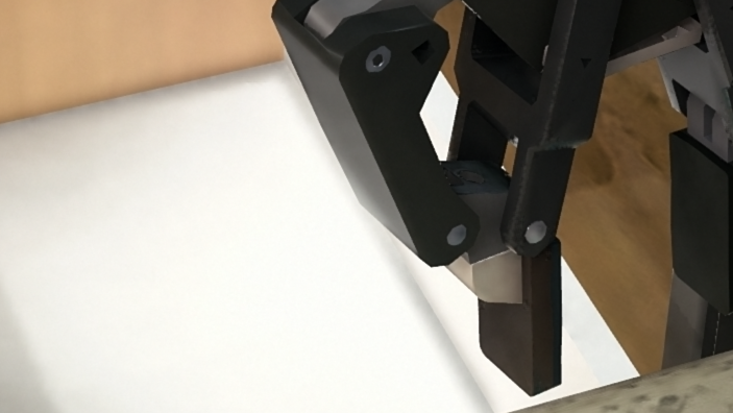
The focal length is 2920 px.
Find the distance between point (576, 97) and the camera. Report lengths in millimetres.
564mm
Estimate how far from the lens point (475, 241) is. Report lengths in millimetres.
582mm
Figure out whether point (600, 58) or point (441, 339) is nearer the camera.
point (600, 58)
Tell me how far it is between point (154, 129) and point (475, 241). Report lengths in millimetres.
445mm
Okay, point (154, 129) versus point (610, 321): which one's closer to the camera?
point (154, 129)
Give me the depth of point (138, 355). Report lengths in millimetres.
932mm
